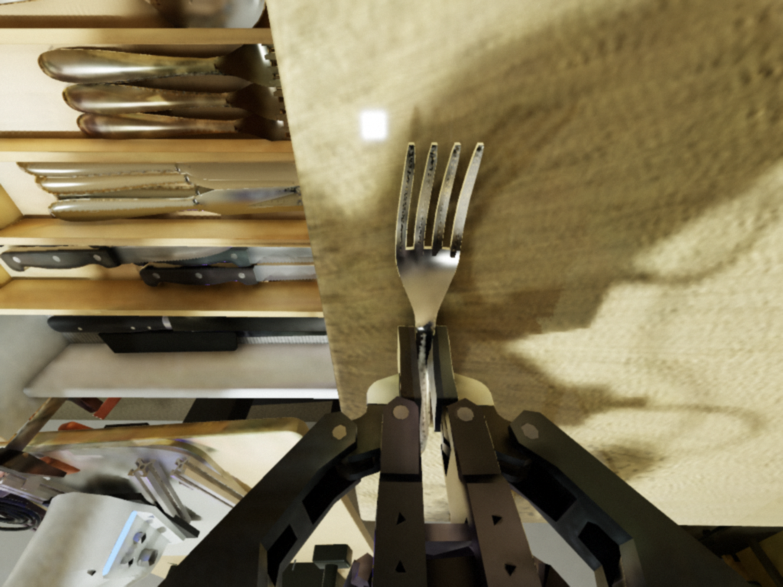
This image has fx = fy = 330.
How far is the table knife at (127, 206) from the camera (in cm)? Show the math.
Physical size ≈ 16.9 cm
Endpoints: (48, 210), (269, 199)
Apparent size = √((269 − 48)² + (210 − 199)²) = 221 px
Depth = focal length × physical size / apparent size = 330 × 16.9 / 221 = 25.2 cm
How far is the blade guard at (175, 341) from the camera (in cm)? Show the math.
Physical size ≈ 14.0 cm
Endpoints: (105, 343), (237, 340)
Apparent size = √((237 − 105)² + (343 − 340)²) = 132 px
Depth = focal length × physical size / apparent size = 330 × 14.0 / 132 = 35.0 cm
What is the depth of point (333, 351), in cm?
16.2
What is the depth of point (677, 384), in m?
0.17
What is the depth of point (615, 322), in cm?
14.8
